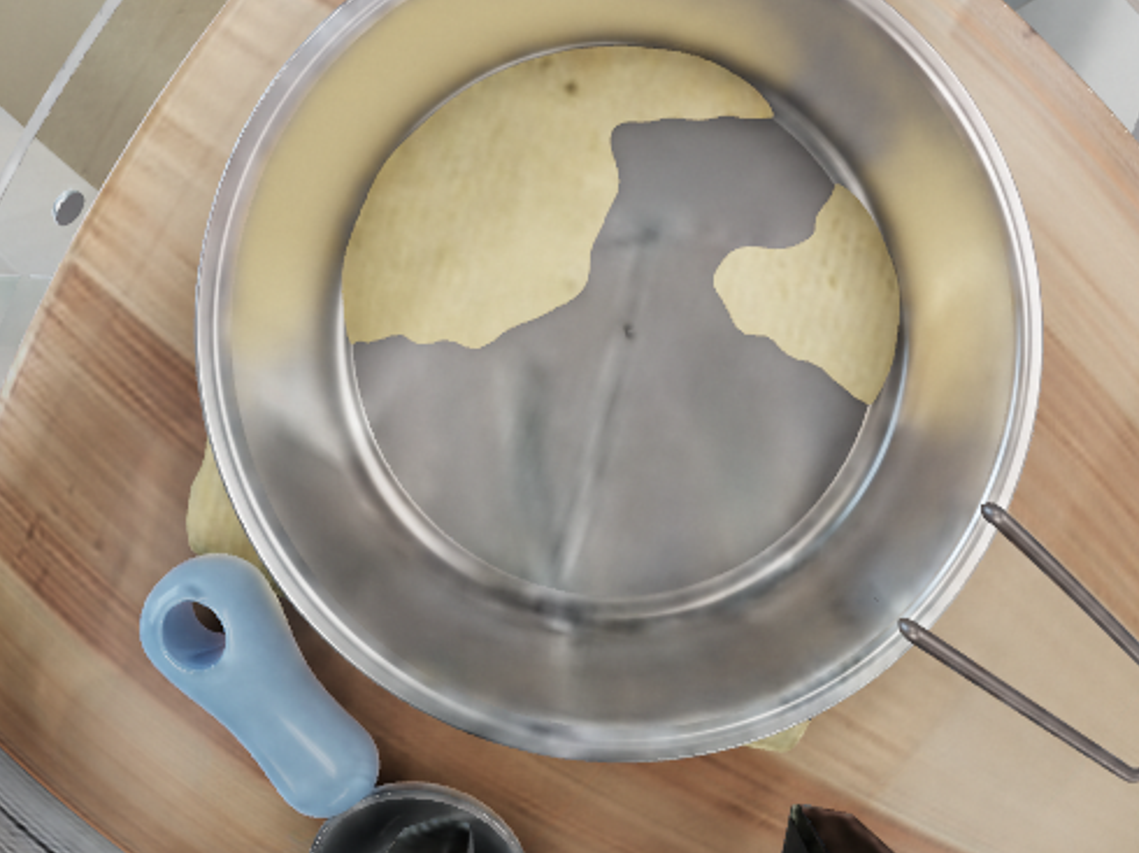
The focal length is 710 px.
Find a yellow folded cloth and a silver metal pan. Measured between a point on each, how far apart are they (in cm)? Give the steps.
Yellow folded cloth: pixel (507, 182), depth ~ 9.6 cm
Silver metal pan: pixel (449, 531), depth ~ 10.0 cm
Gap in the image plane ~ 5.0 cm
Depth gap = 10.0 - 9.6 = 0.4 cm
Distance = sqrt(gap in the image plane**2 + depth gap**2) = sqrt(5.0**2 + 0.4**2) = 5.0 cm
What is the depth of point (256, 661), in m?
0.09
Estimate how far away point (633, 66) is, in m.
0.10
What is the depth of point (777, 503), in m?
0.10
